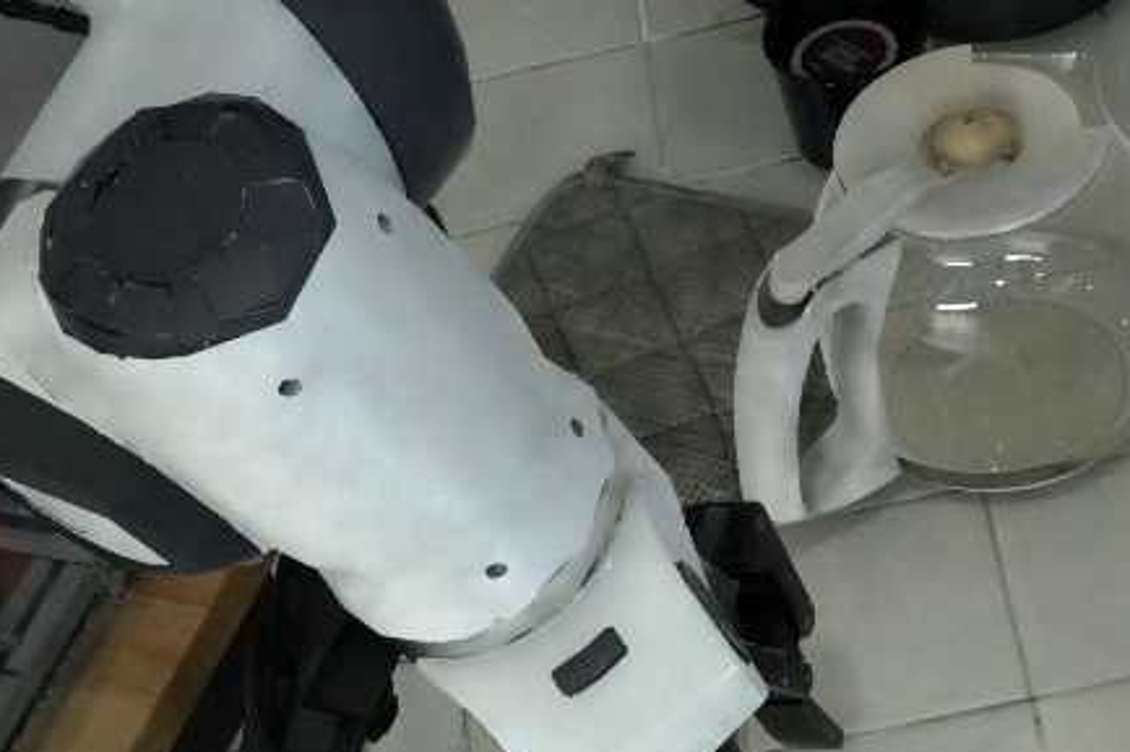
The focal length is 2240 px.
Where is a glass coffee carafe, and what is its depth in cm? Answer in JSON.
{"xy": [977, 376], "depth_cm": 85.0}
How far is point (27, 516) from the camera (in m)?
1.209
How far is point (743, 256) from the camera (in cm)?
101.7
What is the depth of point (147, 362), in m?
0.489
